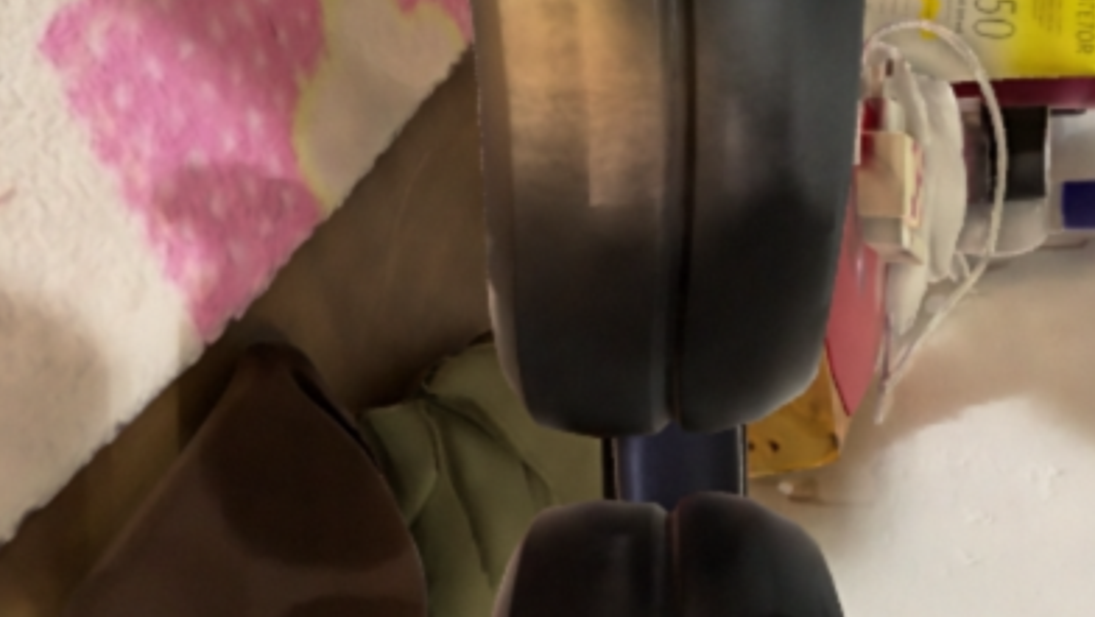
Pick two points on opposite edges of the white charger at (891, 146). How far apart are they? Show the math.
Physical size ≈ 9.4 cm
Edges: (891, 58), (891, 262)
Size in the image = 262 - 58 = 204 px
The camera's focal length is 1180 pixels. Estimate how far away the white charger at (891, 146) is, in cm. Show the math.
Distance = focal length · physical size / size in the image = 1180 · 9.4 / 204 = 54.4 cm
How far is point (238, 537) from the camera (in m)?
0.220
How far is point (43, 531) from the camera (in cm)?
20.7
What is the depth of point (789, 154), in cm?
8.7
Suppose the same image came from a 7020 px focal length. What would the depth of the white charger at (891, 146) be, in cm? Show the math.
Distance = focal length · physical size / size in the image = 7020 · 9.4 / 204 = 323.5 cm
